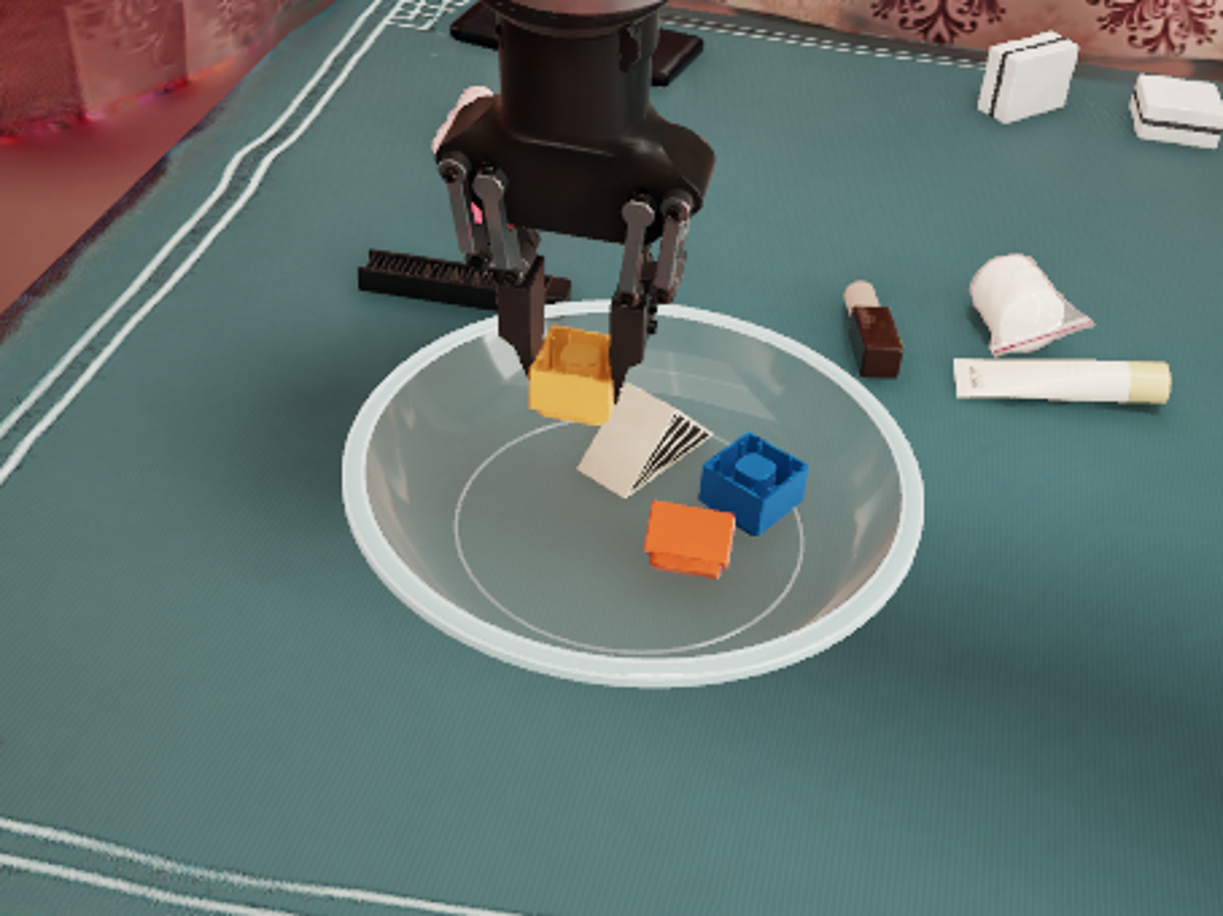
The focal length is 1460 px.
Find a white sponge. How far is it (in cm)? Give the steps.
Pixel: (1014, 90)
Opposite edges: (1019, 118), (1037, 35)
Size in pixels = sqrt((1037 - 1019)^2 + (118 - 35)^2) = 85 px
Actual size ≈ 5.6 cm
Distance from the camera = focal length * actual size / size in pixels = 1460 * 5.6 / 85 = 96.2 cm
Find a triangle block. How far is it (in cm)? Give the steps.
Pixel: (637, 443)
Opposite edges: (618, 495), (670, 404)
Size in pixels = sqrt((670 - 618)^2 + (495 - 404)^2) = 105 px
Actual size ≈ 4.4 cm
Distance from the camera = focal length * actual size / size in pixels = 1460 * 4.4 / 105 = 61.2 cm
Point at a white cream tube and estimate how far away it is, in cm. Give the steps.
Pixel: (1057, 375)
Opposite edges: (956, 378), (1131, 381)
Size in pixels = sqrt((1131 - 956)^2 + (381 - 378)^2) = 175 px
Actual size ≈ 8.0 cm
Distance from the camera = focal length * actual size / size in pixels = 1460 * 8.0 / 175 = 66.7 cm
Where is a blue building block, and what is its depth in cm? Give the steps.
Pixel: (725, 480)
Opposite edges: (714, 455), (791, 509)
Size in pixels = sqrt((791 - 714)^2 + (509 - 455)^2) = 94 px
Actual size ≈ 3.9 cm
Distance from the camera = focal length * actual size / size in pixels = 1460 * 3.9 / 94 = 60.6 cm
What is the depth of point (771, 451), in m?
0.612
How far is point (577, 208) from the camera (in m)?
0.497
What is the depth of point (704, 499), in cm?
60.5
